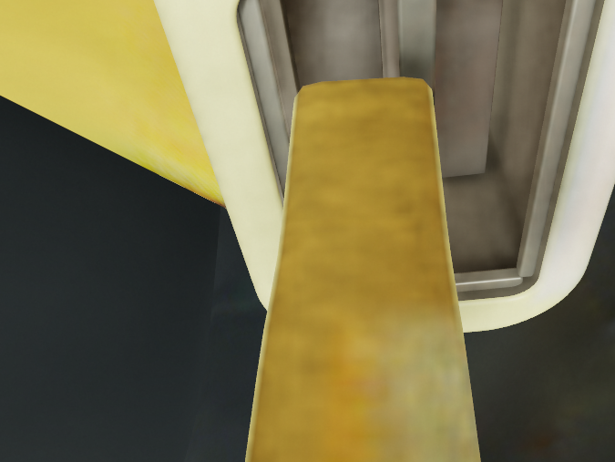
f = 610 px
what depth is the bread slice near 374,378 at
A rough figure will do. 8 centimeters
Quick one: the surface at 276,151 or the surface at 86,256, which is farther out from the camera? the surface at 86,256
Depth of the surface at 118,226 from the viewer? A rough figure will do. 85 centimeters
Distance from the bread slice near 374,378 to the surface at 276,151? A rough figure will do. 12 centimeters
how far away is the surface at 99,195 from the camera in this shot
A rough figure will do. 86 centimeters
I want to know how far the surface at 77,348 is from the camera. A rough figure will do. 72 centimeters
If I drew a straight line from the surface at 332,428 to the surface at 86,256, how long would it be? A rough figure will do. 77 centimeters
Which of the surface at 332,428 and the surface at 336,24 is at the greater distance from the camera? the surface at 336,24
